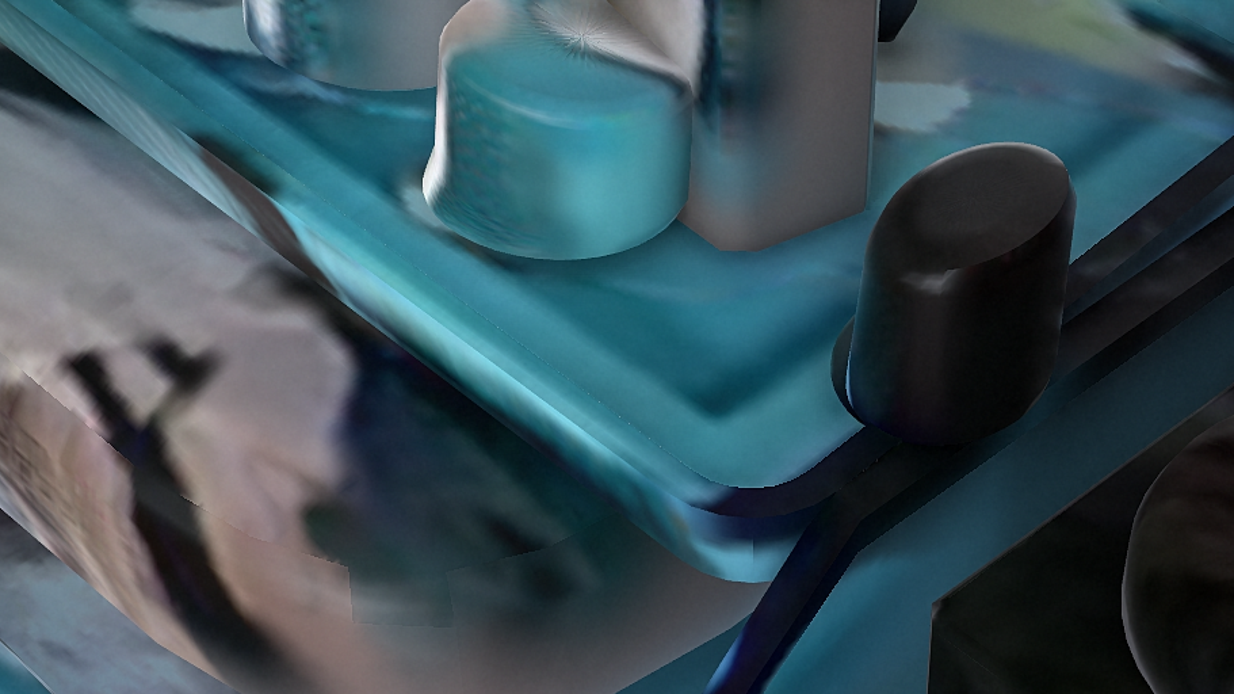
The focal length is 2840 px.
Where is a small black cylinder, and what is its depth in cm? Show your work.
Pixel: (948, 281)
Edges: (916, 444), (1012, 142)
Size in pixels = sqrt((1012 - 916)^2 + (444 - 142)^2) = 317 px
Physical size ≈ 6.5 cm
Depth = focal length * physical size / size in pixels = 2840 * 6.5 / 317 = 58.2 cm
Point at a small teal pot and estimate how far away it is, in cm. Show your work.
Pixel: (533, 84)
Edges: (436, 123), (690, 135)
Size in pixels = sqrt((690 - 436)^2 + (135 - 123)^2) = 254 px
Physical size ≈ 5.7 cm
Depth = focal length * physical size / size in pixels = 2840 * 5.7 / 254 = 63.7 cm
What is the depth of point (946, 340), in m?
0.56
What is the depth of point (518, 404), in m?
0.62
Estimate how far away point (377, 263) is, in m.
0.64
